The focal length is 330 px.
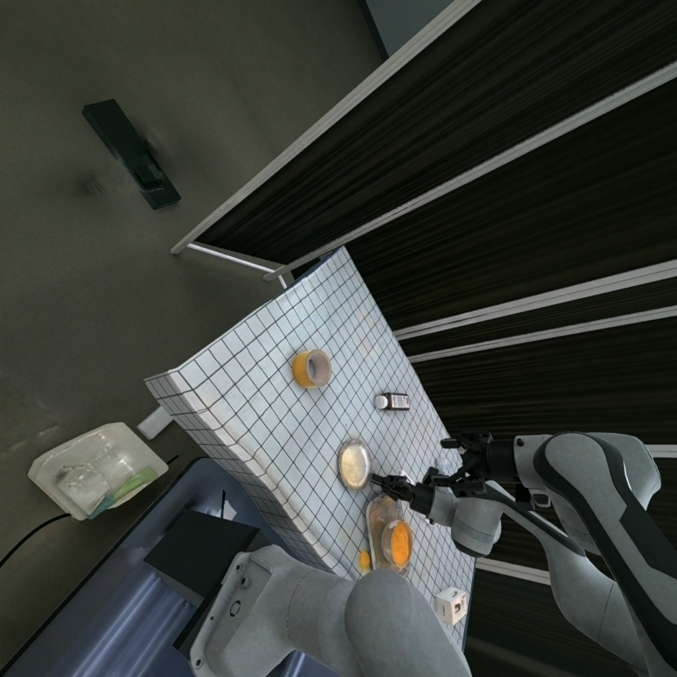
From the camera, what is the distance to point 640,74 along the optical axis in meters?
0.800

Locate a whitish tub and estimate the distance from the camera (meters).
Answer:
(114,453), 1.001 meters

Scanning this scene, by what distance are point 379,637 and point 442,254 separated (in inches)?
46.11

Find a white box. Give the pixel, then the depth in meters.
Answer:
(455, 608), 1.083 meters

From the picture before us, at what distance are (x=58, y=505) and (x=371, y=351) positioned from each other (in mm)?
1070

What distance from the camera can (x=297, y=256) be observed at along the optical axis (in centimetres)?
157.3

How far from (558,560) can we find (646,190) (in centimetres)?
98.1

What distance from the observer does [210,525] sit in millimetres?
780

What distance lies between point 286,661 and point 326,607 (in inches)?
11.90

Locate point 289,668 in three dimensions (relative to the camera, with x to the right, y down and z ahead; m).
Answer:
(-0.096, 0.652, 0.648)

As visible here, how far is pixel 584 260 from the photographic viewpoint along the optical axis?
104.9cm

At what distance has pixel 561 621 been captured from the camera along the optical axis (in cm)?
134.3

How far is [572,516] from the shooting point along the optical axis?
1.428 ft

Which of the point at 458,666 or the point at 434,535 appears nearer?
the point at 458,666

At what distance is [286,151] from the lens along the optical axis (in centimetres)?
93.8

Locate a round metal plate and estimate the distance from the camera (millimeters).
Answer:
(358, 467), 934 millimeters

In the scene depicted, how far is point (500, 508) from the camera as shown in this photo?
29.58 inches

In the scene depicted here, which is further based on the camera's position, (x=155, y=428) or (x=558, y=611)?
(x=558, y=611)

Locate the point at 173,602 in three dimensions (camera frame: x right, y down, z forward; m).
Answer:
(-0.425, 0.680, 0.845)

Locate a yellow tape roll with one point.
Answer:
(320, 379)

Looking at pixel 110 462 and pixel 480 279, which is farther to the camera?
pixel 480 279
